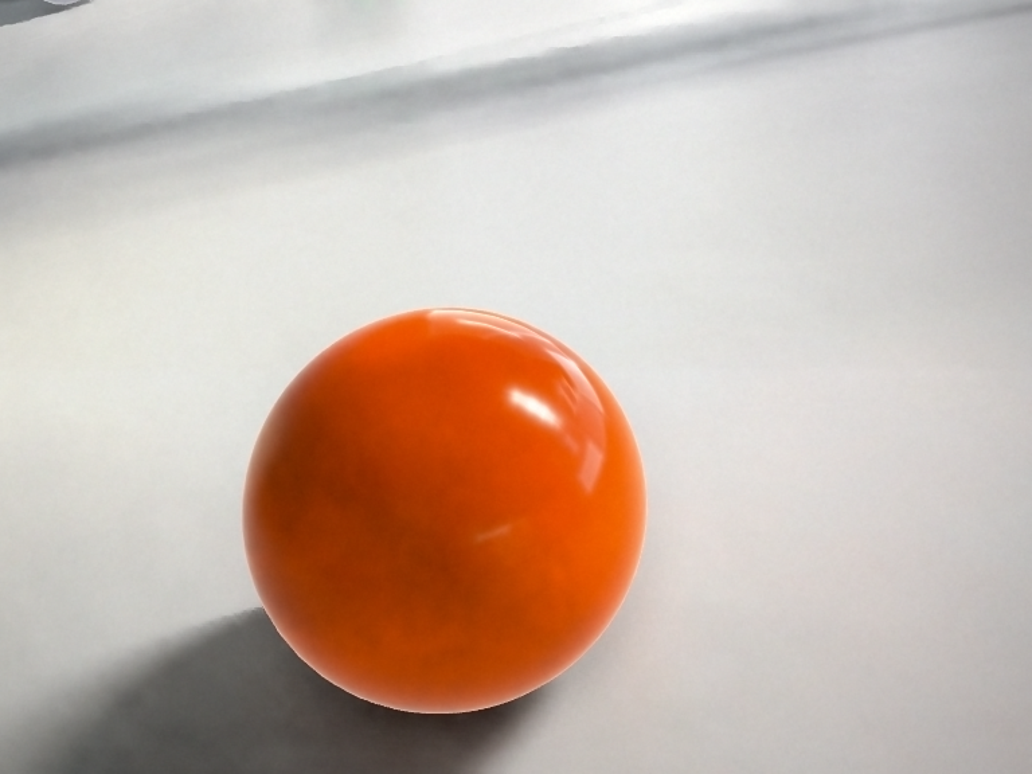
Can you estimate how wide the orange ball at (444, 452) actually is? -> 49 mm
